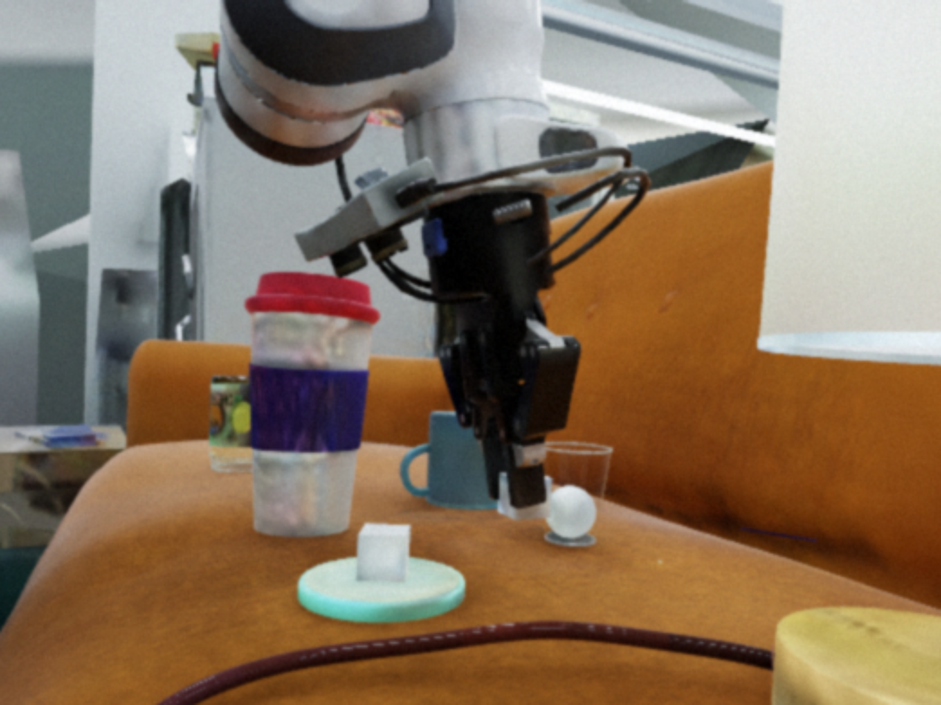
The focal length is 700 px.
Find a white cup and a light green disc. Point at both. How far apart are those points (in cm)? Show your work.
White cup: pixel (309, 390), depth ~ 48.0 cm
Light green disc: pixel (437, 581), depth ~ 36.1 cm
Difference in the image plane ~ 13.6 cm
Depth difference = 48.0 - 36.1 = 11.9 cm
Distance = sqrt(difference in the image plane**2 + depth difference**2) = sqrt(13.6**2 + 11.9**2) = 18.1 cm
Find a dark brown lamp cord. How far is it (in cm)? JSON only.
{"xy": [529, 628], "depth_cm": 27.3}
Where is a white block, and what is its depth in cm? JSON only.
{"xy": [543, 512], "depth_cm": 42.7}
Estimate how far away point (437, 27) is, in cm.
35.6
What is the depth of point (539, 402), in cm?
37.9
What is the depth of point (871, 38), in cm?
20.3
